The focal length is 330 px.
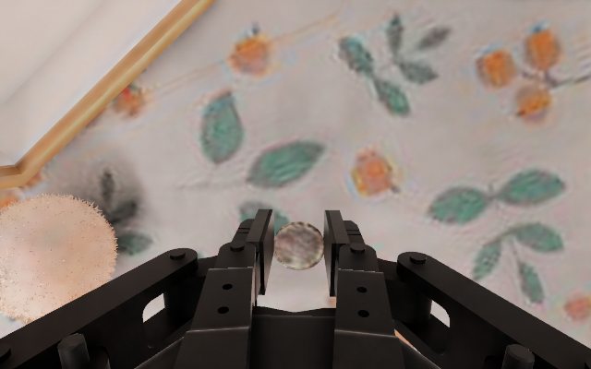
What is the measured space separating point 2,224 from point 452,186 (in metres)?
0.237

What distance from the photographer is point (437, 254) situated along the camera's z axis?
0.676 ft

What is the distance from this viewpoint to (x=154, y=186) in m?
0.206

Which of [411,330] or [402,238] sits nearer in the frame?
[411,330]

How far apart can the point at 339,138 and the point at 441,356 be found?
0.130 metres

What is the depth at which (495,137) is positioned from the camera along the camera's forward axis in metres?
0.195

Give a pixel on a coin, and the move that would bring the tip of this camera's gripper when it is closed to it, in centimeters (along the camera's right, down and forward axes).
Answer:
[289, 245], offset (-0.4, 0.6, 0.8)

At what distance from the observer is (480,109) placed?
19.2 cm

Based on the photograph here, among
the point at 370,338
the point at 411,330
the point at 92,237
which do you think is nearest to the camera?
the point at 370,338

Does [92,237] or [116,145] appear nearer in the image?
[92,237]

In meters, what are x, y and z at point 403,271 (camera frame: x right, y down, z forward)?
(0.033, 0.027, 0.103)

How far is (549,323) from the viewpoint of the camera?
0.210m

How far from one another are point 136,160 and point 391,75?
6.31 inches

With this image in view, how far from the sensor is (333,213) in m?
0.147

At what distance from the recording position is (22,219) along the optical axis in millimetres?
162

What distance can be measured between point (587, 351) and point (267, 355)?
2.62 inches

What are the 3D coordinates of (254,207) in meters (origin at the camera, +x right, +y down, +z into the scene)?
(-0.025, 0.014, 0.206)

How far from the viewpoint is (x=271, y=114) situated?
19.7 cm
